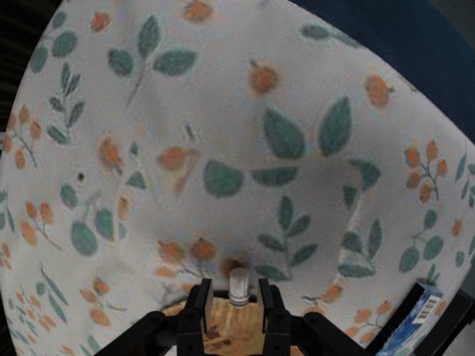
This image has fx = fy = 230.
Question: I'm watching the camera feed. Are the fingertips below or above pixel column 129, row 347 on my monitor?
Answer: The fingertips appear above pixel column 129, row 347 in the photo.

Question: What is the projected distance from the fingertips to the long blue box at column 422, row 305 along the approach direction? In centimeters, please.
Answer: Something like 0.9 cm.

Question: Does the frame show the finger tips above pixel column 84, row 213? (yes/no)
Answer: No.

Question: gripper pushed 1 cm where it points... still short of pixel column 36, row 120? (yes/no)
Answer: Yes

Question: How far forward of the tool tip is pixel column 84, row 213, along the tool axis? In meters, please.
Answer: About 0.029 m along the axis.

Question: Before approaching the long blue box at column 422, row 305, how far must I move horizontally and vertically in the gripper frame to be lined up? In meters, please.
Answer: Move 0.206 m right and 0.059 m down.

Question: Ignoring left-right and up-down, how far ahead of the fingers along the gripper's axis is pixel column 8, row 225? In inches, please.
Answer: Around 1.2 in forward.

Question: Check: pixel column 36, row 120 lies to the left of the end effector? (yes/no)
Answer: Yes

